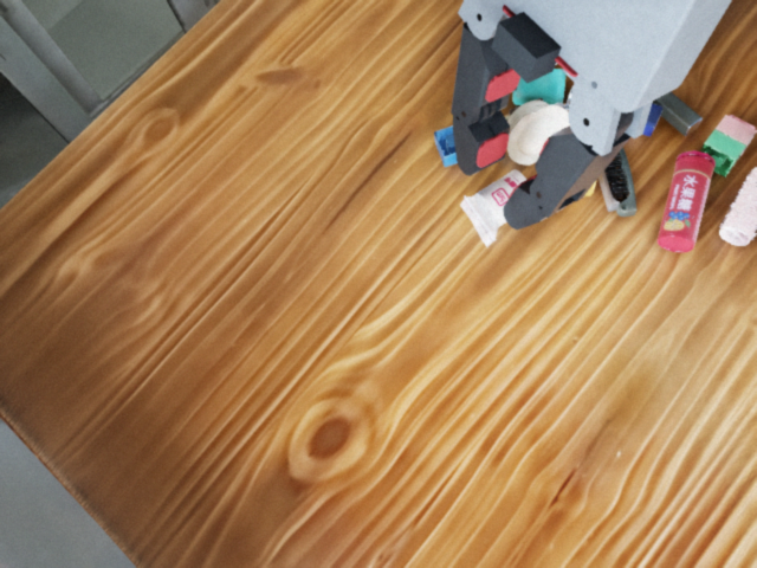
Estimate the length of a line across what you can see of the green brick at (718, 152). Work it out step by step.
Physical size ~ 3.3 cm
Endpoints: (704, 143), (735, 162)
Apparent size = sqrt((735 - 704)**2 + (162 - 143)**2) = 36 px
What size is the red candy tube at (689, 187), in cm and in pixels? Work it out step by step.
Physical size ~ 9.5 cm
Endpoints: (673, 252), (698, 151)
Apparent size = sqrt((698 - 673)**2 + (252 - 151)**2) = 104 px
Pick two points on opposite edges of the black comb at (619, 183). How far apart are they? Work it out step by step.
Physical size ~ 2.9 cm
Endpoints: (602, 189), (632, 180)
Apparent size = sqrt((632 - 602)**2 + (189 - 180)**2) = 31 px
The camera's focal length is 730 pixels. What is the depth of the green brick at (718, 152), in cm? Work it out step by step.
Distance from the camera = focal length * physical size / apparent size = 730 * 3.3 / 36 = 66.9 cm
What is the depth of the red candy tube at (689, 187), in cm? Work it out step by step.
Distance from the camera = focal length * physical size / apparent size = 730 * 9.5 / 104 = 66.7 cm
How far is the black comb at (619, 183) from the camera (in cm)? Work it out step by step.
Distance from the camera = focal length * physical size / apparent size = 730 * 2.9 / 31 = 68.3 cm
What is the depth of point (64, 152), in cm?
80.7
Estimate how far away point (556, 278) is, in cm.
67.7
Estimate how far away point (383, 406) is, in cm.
65.4
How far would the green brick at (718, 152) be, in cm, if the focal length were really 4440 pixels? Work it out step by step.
Distance from the camera = focal length * physical size / apparent size = 4440 * 3.3 / 36 = 407.0 cm
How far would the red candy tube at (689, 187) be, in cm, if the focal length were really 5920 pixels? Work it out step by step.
Distance from the camera = focal length * physical size / apparent size = 5920 * 9.5 / 104 = 540.8 cm
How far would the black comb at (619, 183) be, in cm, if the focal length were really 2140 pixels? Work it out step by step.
Distance from the camera = focal length * physical size / apparent size = 2140 * 2.9 / 31 = 200.2 cm
